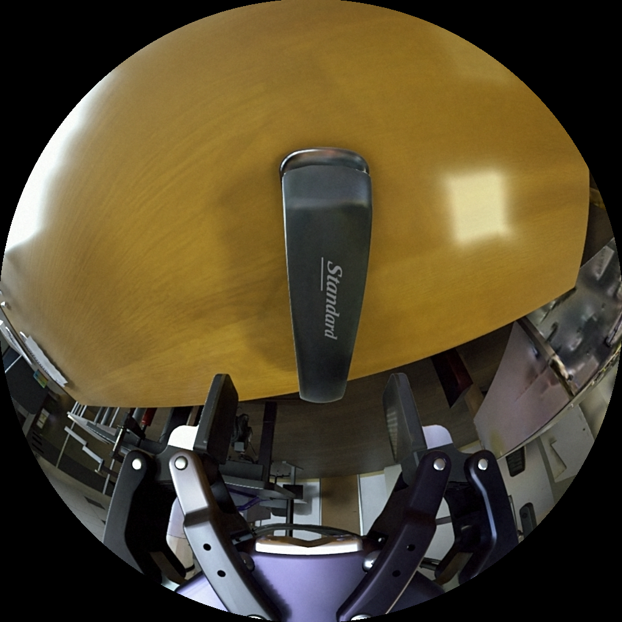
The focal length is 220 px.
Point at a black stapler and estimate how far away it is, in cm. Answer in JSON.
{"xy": [311, 175], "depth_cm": 6.4}
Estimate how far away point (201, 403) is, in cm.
25.1
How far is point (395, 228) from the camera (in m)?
0.11
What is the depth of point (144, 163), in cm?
8.4
